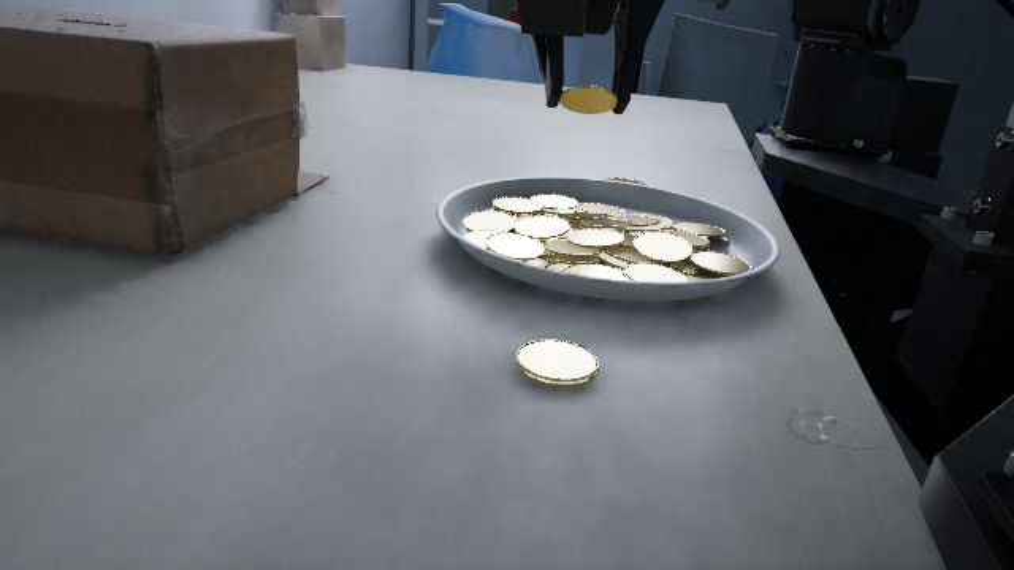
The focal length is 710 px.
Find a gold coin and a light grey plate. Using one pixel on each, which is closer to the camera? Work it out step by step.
Gold coin: at (575, 102), depth ≈ 40.8 cm
Light grey plate: at (628, 198), depth ≈ 50.4 cm
Compare the depths: 40.8 < 50.4
Answer: gold coin
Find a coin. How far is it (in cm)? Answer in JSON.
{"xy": [564, 249], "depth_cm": 39.0}
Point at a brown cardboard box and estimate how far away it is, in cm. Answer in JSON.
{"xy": [200, 110], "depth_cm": 35.6}
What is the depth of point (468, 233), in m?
0.413
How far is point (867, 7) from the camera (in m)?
0.599
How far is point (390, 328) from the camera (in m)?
0.307
